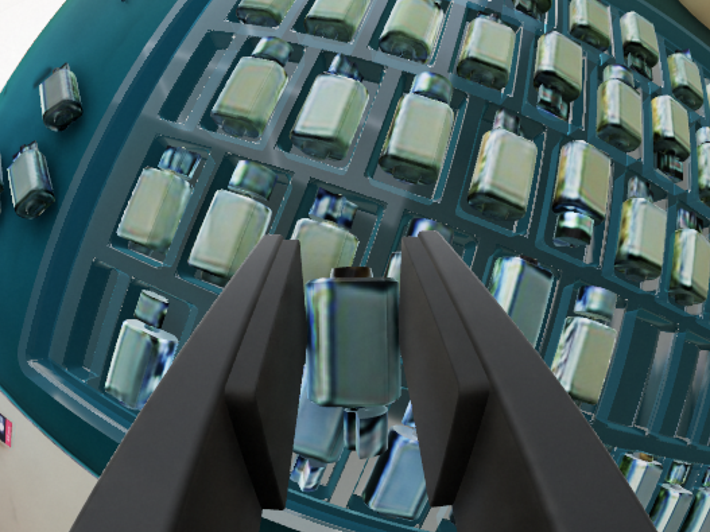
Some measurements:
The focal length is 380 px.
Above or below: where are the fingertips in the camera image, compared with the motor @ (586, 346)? above
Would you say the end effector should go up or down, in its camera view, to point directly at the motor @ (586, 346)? down
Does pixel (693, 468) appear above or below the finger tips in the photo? below
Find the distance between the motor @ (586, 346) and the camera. around 0.098 m
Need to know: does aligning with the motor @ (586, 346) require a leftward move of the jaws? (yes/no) no
